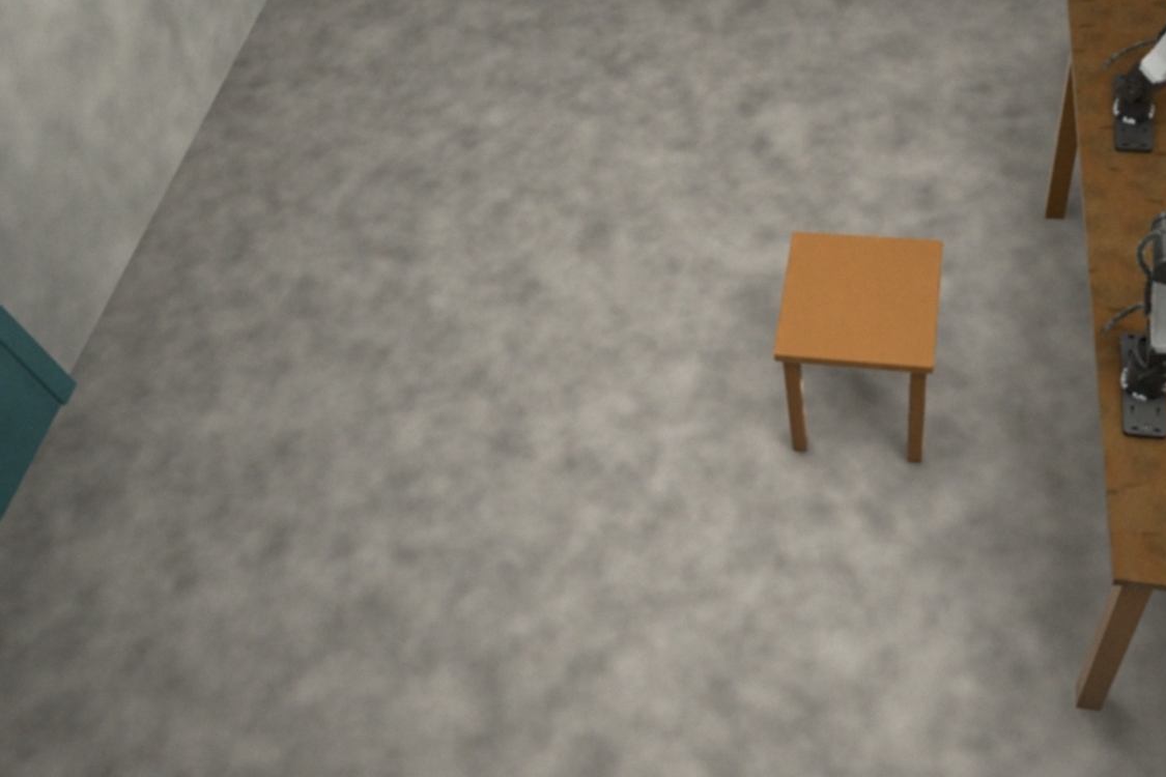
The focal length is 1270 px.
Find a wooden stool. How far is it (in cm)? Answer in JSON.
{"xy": [870, 294], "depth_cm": 264.5}
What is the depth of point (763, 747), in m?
2.56
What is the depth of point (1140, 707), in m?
2.51
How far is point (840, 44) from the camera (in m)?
3.71
